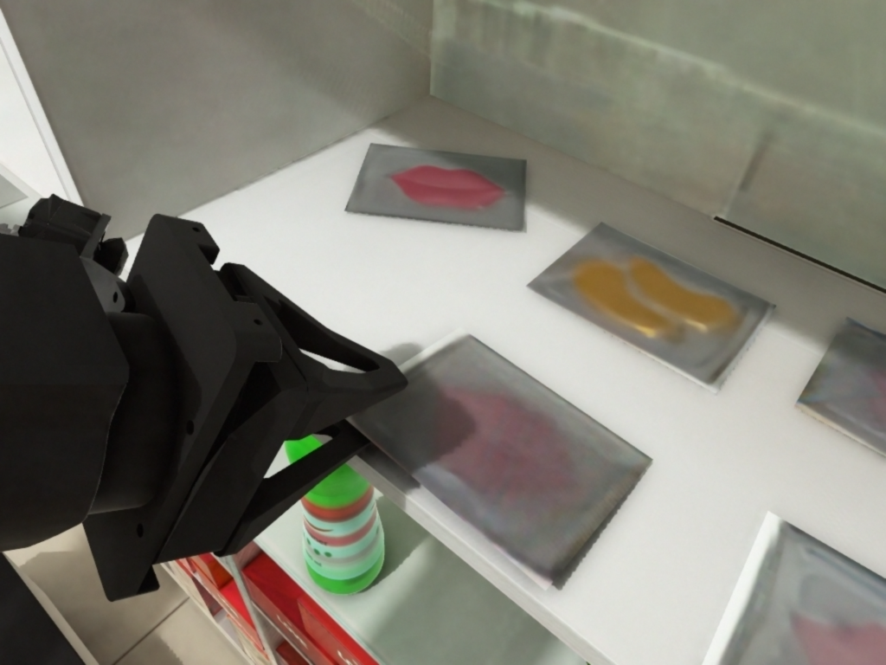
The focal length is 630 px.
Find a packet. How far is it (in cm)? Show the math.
Position in the image: (508, 422)
Edges: (407, 360), (599, 525)
Size in the image = √((599 − 407)² + (525 − 360)²) = 253 px
Actual size ≈ 10.9 cm
Distance = focal length × actual size ÷ size in the image = 630 × 10.9 ÷ 253 = 27.1 cm
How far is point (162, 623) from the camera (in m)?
1.23
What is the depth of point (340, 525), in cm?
40.2
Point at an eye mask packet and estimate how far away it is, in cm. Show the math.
Position in the image: (700, 306)
Edges: (568, 249), (746, 349)
Size in the image = √((746 − 568)² + (349 − 249)²) = 204 px
Actual size ≈ 10.9 cm
Distance = focal length × actual size ÷ size in the image = 630 × 10.9 ÷ 204 = 33.7 cm
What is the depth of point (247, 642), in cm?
100.3
